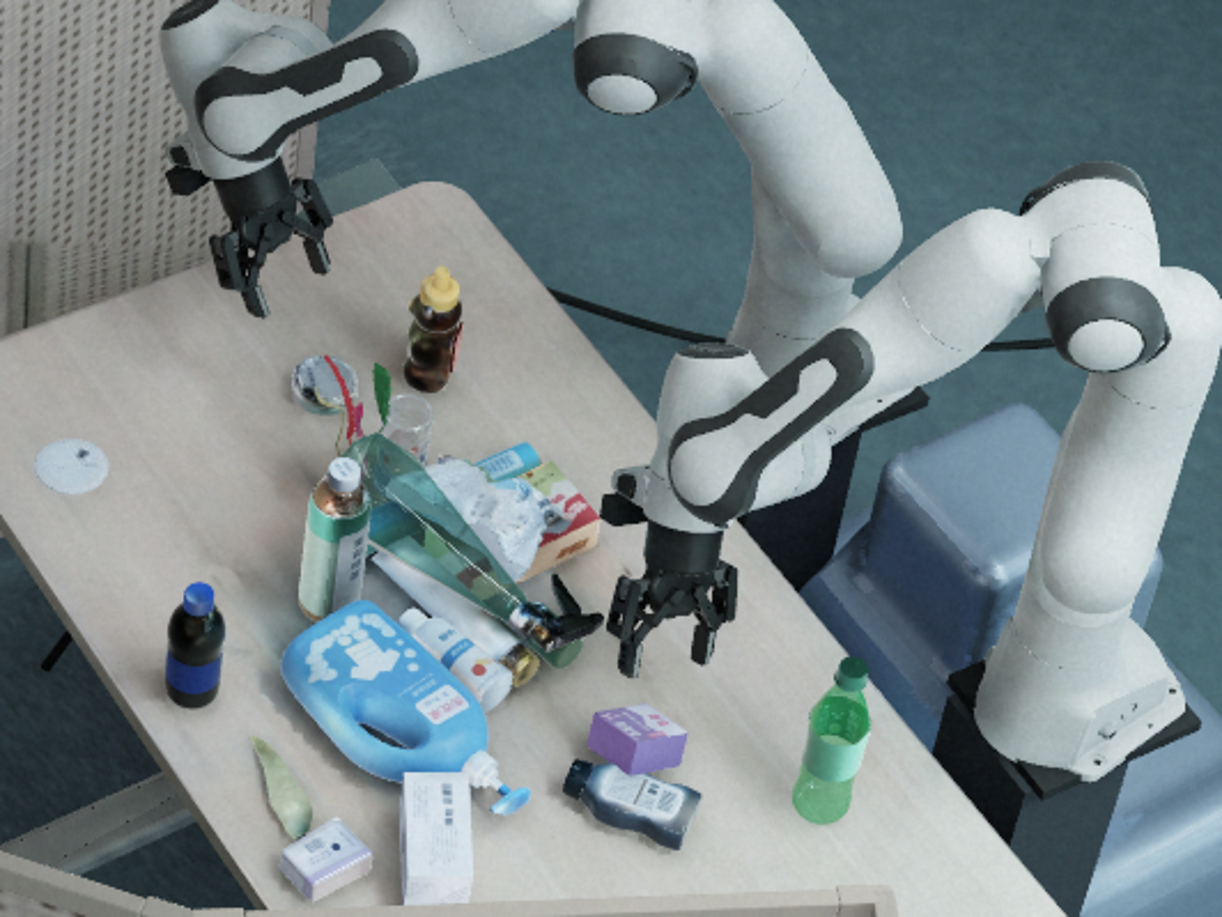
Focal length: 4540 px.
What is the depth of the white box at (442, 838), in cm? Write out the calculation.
True size: about 6.9 cm
Edges: (399, 838), (470, 838)
Size in pixels = 470 - 399 = 71 px
Depth = focal length * true size / size in pixels = 4540 * 6.9 / 71 = 441.2 cm
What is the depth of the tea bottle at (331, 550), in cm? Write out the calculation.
True size: about 6.2 cm
Edges: (303, 547), (365, 554)
Size in pixels = sqrt((365 - 303)^2 + (554 - 547)^2) = 62 px
Depth = focal length * true size / size in pixels = 4540 * 6.2 / 62 = 454.0 cm
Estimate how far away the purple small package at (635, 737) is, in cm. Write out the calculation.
True size: about 9.6 cm
Edges: (598, 712), (677, 766)
Size in pixels = sqrt((677 - 598)^2 + (766 - 712)^2) = 96 px
Depth = focal length * true size / size in pixels = 4540 * 9.6 / 96 = 454.0 cm
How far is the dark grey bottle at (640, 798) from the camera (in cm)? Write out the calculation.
True size: about 5.9 cm
Edges: (630, 831), (649, 774)
Size in pixels = sqrt((649 - 630)^2 + (831 - 774)^2) = 60 px
Depth = focal length * true size / size in pixels = 4540 * 5.9 / 60 = 446.4 cm
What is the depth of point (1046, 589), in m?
4.465
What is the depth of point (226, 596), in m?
4.616
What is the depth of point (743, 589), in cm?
471.8
